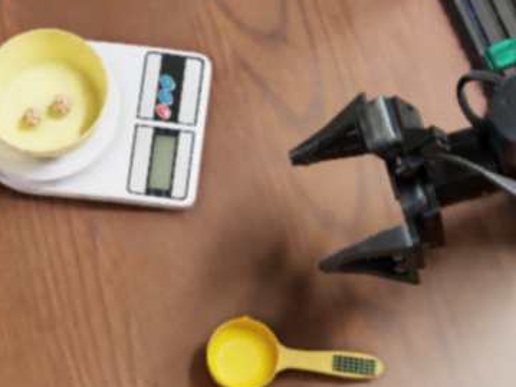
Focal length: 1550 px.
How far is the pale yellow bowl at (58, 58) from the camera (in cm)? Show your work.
True size ≈ 11.5 cm
Edge pixels: (15, 147), (71, 34)
Apparent size = √((71 − 15)² + (147 − 34)²) = 126 px
Depth = focal length × true size / apparent size = 1550 × 11.5 / 126 = 141.5 cm
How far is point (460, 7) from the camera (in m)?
1.458
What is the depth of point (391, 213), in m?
1.427
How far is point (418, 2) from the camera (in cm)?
148.4
